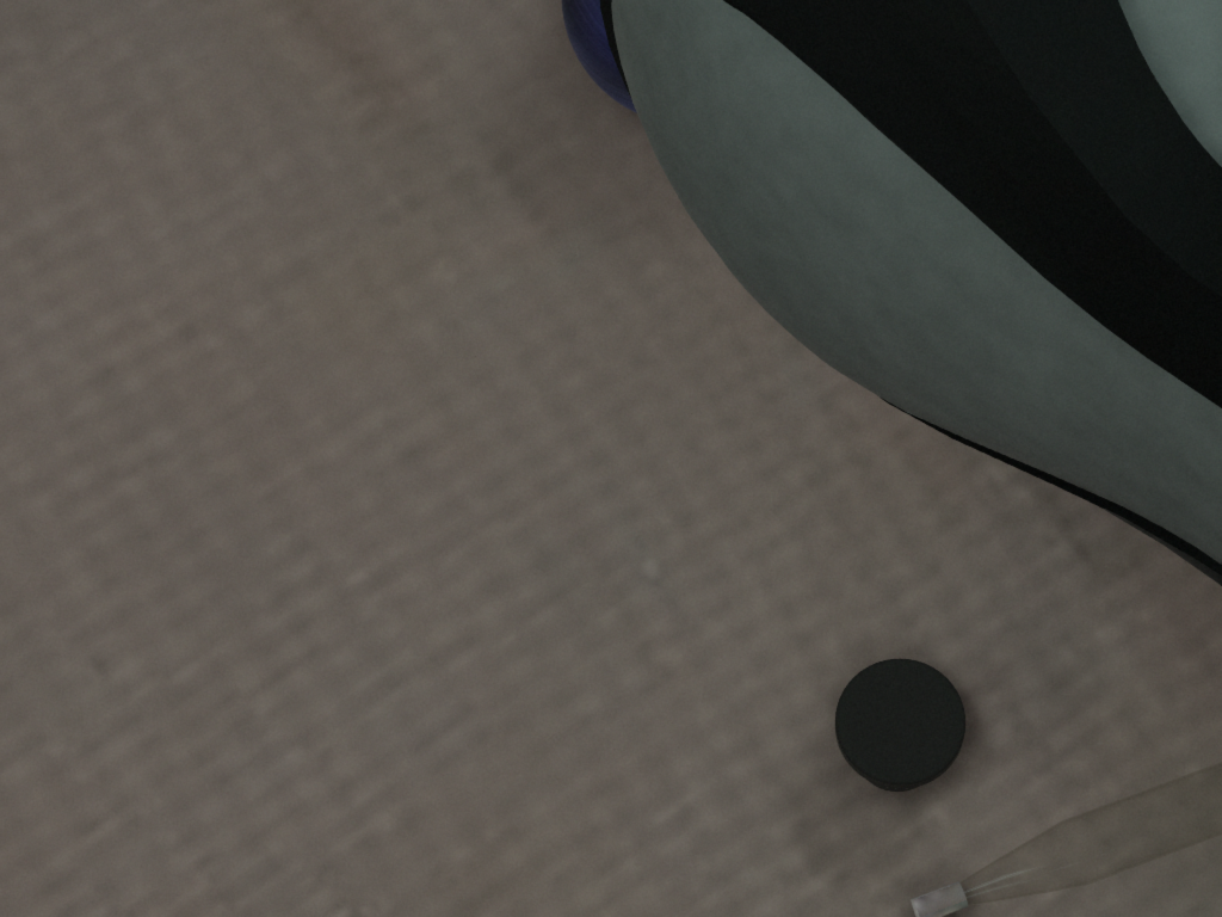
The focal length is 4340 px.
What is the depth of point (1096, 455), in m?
0.457
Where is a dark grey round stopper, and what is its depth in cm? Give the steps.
Location: (911, 726)
Endpoints: (900, 659), (900, 791)
Apparent span = 791 − 659 = 132 px
Real span ≈ 3.1 cm
Distance from the camera = focal length × real span / apparent span = 4340 × 3.1 / 132 = 101.9 cm
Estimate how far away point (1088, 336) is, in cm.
44.1
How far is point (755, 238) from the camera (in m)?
0.476
